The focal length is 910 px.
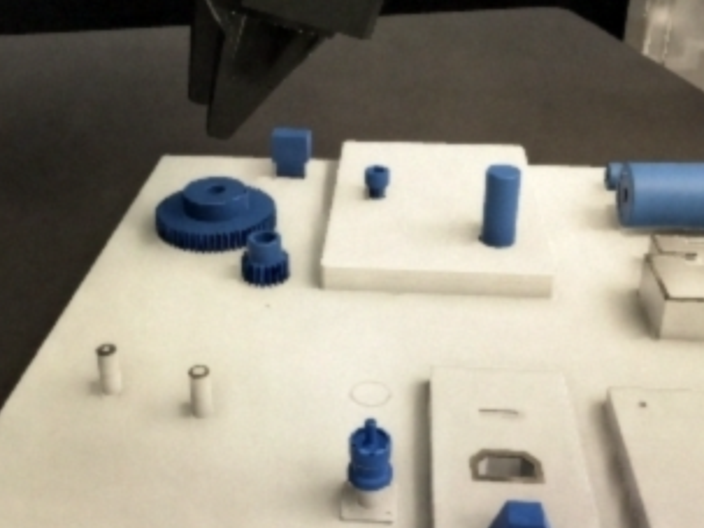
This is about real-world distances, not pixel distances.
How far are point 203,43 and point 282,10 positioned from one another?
0.127 metres

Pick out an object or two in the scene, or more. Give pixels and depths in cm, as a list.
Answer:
- blue cylindrical peg [496,184]: 41.0 cm

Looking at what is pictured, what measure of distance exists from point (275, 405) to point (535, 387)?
9.7 centimetres

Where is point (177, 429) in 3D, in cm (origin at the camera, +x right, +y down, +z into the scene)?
(-6.4, 6.0, 33.3)

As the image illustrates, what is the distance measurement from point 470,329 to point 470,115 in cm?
27.9

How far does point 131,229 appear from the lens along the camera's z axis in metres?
0.468

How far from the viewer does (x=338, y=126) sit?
0.614m

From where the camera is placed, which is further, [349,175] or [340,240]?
[349,175]

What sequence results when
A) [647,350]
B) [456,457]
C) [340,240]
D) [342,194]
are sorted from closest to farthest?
[456,457] < [647,350] < [340,240] < [342,194]

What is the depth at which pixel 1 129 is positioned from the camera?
0.609m

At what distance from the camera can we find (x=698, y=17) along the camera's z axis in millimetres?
1317

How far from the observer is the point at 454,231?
439 millimetres

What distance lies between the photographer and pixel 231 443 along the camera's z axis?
0.326 metres

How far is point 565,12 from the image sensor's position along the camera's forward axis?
0.883 meters

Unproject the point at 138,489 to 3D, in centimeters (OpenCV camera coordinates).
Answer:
(-7.2, 7.5, 30.6)

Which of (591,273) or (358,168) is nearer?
(591,273)

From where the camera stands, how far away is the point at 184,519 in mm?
294

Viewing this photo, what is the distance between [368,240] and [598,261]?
0.112 m
